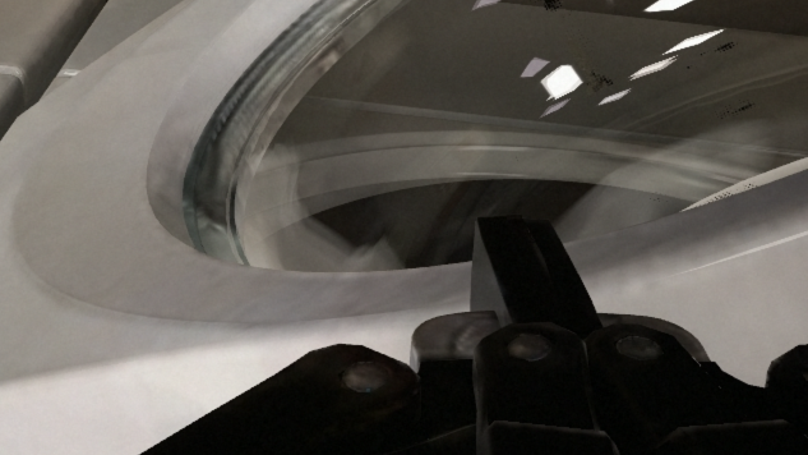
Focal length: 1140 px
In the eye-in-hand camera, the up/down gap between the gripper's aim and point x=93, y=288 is 7.2 cm down.
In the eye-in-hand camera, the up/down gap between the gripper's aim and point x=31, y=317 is 8.1 cm down.
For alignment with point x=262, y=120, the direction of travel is left.
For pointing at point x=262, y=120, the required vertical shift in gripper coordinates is down.
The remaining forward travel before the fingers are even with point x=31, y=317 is 14.2 cm.
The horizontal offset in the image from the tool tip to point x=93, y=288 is 9.0 cm left.
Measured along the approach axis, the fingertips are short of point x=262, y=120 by 32.5 cm.
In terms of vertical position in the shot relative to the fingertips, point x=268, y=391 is further down.
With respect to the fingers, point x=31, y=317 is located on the left.
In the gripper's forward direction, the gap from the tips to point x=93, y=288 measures 14.2 cm.
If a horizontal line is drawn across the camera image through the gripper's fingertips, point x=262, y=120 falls above it.
